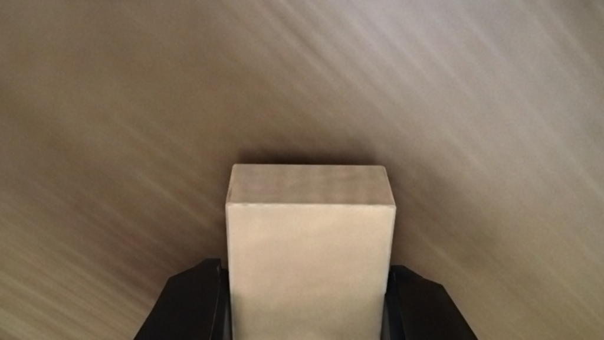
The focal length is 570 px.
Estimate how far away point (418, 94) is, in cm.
11.2
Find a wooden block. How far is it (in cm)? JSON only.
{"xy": [289, 273], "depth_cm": 10.6}
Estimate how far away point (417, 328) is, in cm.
10.0
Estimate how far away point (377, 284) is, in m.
0.108
